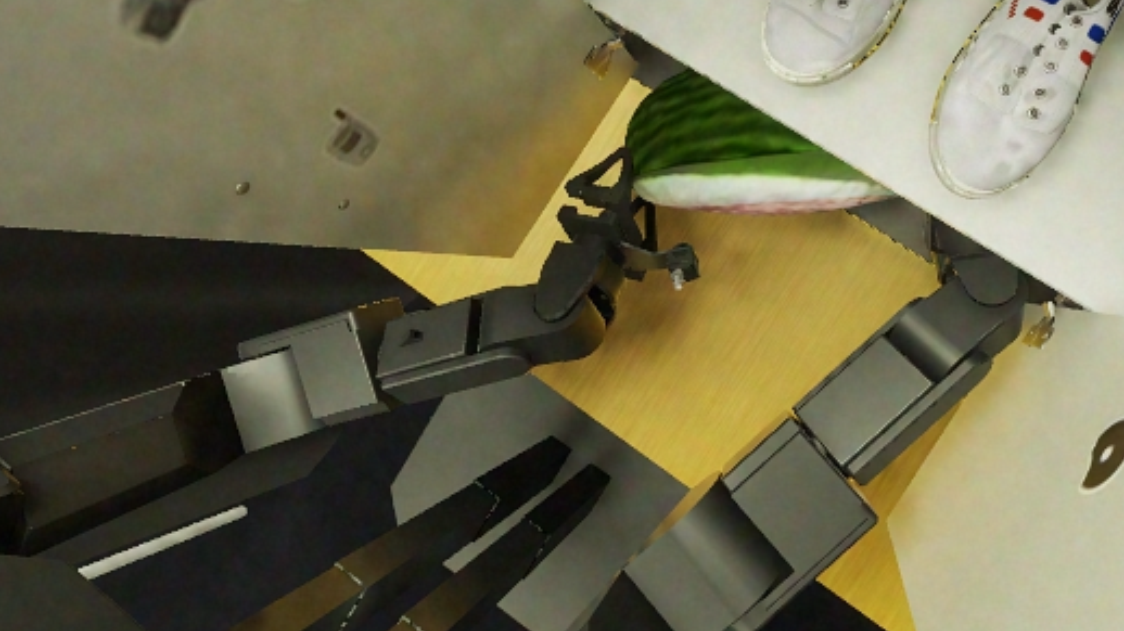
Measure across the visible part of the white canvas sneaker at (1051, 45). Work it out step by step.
Real size ≈ 8.2 cm
Opposite edges: (989, 13), (1090, 66)
Size in pixels = √((1090 - 989)² + (66 - 13)²) = 114 px
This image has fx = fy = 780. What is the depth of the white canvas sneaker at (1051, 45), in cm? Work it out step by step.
Depth = focal length · real size / size in pixels = 780 · 8.2 / 114 = 56.1 cm
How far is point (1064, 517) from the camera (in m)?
0.44
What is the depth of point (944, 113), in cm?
57.4
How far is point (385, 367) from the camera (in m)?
0.74
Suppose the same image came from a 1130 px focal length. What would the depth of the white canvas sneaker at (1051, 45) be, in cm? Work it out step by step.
Depth = focal length · real size / size in pixels = 1130 · 8.2 / 114 = 81.3 cm
